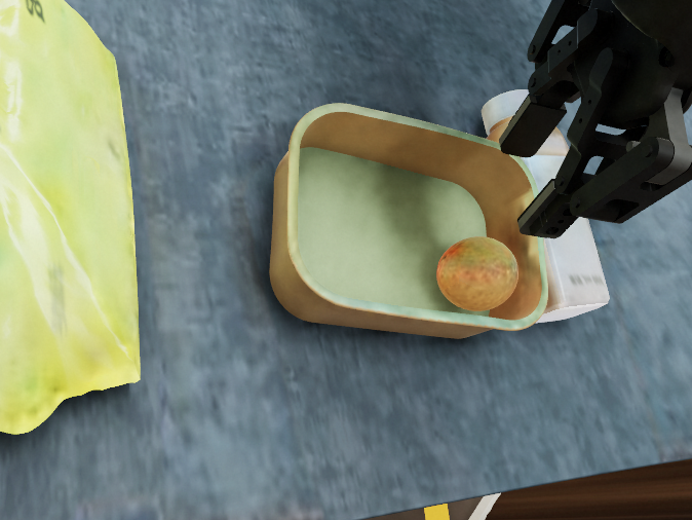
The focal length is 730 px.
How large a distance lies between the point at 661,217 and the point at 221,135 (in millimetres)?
363

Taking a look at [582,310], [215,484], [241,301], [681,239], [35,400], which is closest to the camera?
[35,400]

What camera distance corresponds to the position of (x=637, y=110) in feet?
0.987

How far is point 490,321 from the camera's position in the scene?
41.3 centimetres

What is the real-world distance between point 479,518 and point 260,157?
0.926m

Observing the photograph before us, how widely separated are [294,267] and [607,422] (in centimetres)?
26.2

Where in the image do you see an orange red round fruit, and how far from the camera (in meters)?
(489, 265), 0.431 meters

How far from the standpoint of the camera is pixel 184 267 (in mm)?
403

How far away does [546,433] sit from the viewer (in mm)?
470

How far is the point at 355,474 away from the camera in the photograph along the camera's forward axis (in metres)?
0.406

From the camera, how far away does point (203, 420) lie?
38.1 cm

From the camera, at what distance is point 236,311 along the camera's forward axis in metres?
0.407

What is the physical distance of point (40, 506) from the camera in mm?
338

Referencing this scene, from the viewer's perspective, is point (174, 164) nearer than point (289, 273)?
No

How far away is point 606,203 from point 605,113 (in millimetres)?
40

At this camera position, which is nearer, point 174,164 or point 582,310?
point 174,164

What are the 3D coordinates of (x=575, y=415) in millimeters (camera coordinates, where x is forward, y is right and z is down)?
(484, 154, 105)

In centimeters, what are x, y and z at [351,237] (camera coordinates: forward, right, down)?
(45.0, 0.4, -1.3)
